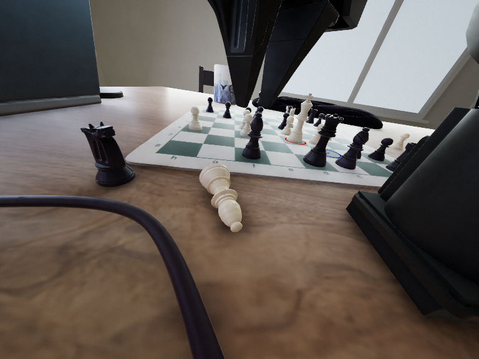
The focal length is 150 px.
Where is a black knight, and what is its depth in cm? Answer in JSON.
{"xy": [117, 165], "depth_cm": 9.6}
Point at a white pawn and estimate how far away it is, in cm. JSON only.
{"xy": [194, 111], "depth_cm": 20.6}
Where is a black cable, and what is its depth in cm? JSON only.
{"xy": [196, 330], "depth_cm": 2.5}
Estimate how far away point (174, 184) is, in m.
0.11
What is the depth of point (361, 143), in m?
0.16
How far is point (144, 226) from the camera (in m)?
0.04
